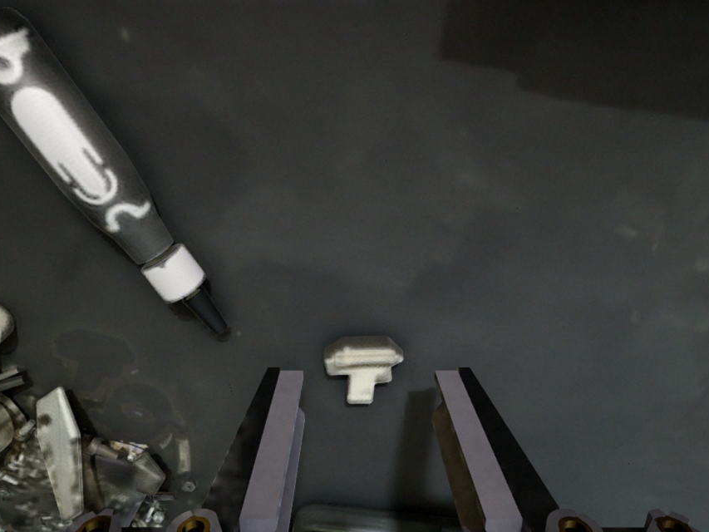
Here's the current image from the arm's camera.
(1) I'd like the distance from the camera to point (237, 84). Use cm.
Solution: 14.6 centimetres
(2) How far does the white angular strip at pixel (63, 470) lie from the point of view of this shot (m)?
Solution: 0.186 metres
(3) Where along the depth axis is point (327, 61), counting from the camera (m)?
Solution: 0.144 metres
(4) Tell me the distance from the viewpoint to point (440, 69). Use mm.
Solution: 145 millimetres
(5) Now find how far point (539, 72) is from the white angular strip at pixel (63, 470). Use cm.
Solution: 22.6 centimetres
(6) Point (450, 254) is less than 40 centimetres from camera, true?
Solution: yes
